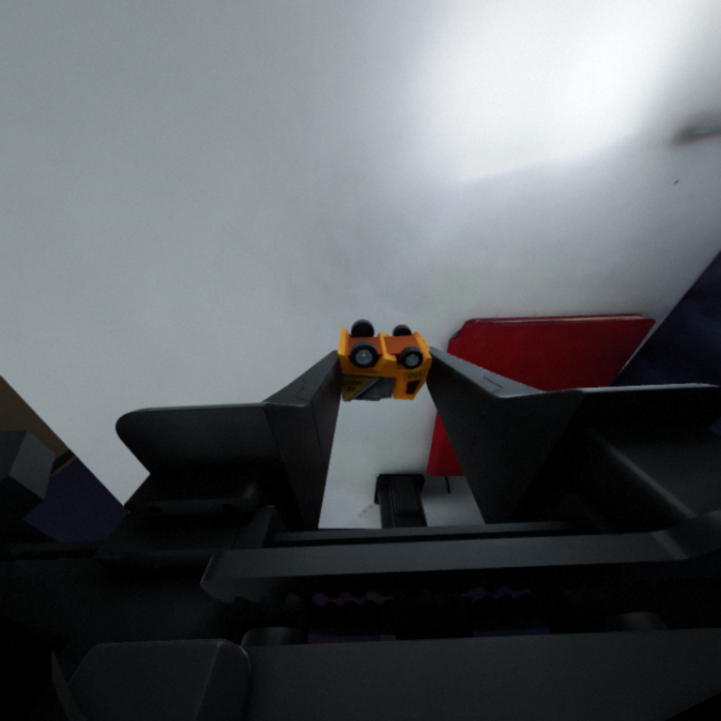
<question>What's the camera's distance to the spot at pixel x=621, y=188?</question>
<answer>0.141 metres.</answer>
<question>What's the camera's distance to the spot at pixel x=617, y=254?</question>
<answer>0.161 metres.</answer>
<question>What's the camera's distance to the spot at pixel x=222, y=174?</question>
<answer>0.134 metres.</answer>
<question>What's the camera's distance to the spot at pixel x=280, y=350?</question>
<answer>0.198 metres.</answer>
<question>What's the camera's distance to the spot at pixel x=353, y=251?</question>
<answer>0.157 metres.</answer>
